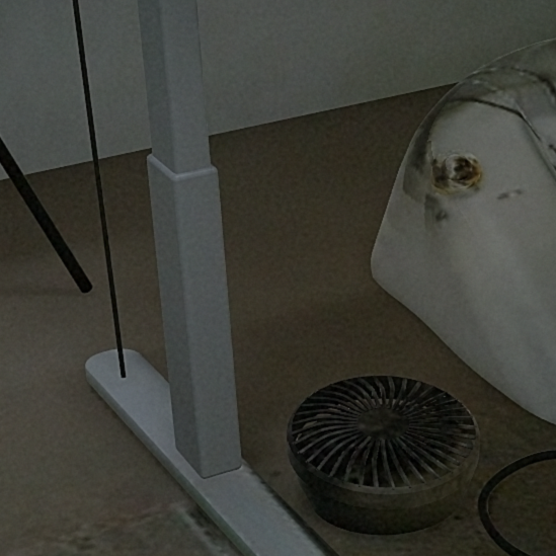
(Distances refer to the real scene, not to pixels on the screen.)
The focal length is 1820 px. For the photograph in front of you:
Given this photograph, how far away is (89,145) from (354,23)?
0.50 meters

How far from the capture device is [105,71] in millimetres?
2907

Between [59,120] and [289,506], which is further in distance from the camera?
[59,120]

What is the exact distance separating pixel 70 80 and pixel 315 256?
58.0cm

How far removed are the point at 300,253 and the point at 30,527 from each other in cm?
73.8

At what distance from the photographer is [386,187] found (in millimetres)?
2767

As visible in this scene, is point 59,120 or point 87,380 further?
point 59,120

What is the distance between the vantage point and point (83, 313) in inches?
96.04

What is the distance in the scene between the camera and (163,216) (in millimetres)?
1879

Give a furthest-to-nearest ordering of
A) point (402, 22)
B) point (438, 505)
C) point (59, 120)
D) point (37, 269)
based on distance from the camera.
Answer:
point (402, 22)
point (59, 120)
point (37, 269)
point (438, 505)

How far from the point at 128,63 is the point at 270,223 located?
0.43 meters

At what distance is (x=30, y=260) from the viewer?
8.550 ft

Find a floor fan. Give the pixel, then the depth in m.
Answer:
(397, 457), 1.942 m

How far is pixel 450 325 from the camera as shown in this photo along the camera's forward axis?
7.445 feet

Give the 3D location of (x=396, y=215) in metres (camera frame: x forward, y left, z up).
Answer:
(2.353, -0.153, 0.081)

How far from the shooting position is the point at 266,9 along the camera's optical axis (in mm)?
2983

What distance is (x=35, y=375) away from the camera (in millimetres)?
2287

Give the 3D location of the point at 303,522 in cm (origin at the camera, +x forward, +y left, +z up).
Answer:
(189.1, -2.6, -25.4)
